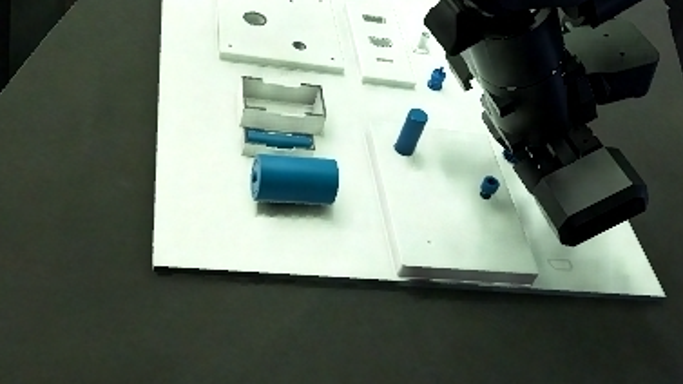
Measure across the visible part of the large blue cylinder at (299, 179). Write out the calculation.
True span ≈ 6.2 cm
Endpoints: (250, 177), (338, 181)
Span in the image = √((338 − 250)² + (181 − 177)²) = 88 px
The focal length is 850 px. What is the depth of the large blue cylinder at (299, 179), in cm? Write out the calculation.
Distance = focal length × true span / span in the image = 850 × 6.2 / 88 = 59.9 cm
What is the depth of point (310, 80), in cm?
73.5
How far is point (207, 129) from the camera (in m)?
0.654
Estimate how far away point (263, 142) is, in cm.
64.2
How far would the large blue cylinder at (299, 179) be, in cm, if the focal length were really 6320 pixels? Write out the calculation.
Distance = focal length × true span / span in the image = 6320 × 6.2 / 88 = 445.3 cm
